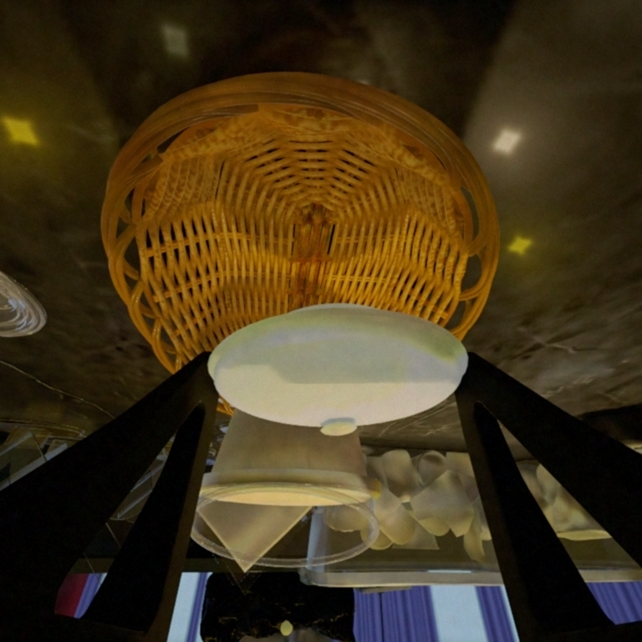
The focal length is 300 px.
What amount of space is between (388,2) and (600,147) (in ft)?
0.333

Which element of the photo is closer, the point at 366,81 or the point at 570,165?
the point at 366,81

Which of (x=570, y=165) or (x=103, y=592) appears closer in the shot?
(x=103, y=592)

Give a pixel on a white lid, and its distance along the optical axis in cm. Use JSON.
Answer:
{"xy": [259, 378], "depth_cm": 8.6}

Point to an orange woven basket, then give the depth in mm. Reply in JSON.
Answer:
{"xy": [191, 159], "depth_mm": 99}

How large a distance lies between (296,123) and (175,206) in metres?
0.059

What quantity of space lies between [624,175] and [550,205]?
2.7 cm

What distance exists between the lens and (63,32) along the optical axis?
0.094m

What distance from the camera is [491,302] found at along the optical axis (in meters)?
0.196

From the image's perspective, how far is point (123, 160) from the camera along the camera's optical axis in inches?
3.01

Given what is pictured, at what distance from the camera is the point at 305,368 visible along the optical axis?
8.0 cm

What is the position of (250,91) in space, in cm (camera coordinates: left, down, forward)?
(1.5, -4.9, 6.3)

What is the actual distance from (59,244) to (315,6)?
0.167 meters

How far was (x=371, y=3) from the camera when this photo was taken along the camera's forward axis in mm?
88

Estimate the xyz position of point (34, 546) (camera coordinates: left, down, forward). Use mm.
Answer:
(36, 28, 37)

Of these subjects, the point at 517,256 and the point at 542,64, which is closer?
the point at 542,64

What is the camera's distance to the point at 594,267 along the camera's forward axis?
6.74 inches

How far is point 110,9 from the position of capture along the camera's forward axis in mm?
89

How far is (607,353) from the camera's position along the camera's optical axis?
0.811ft
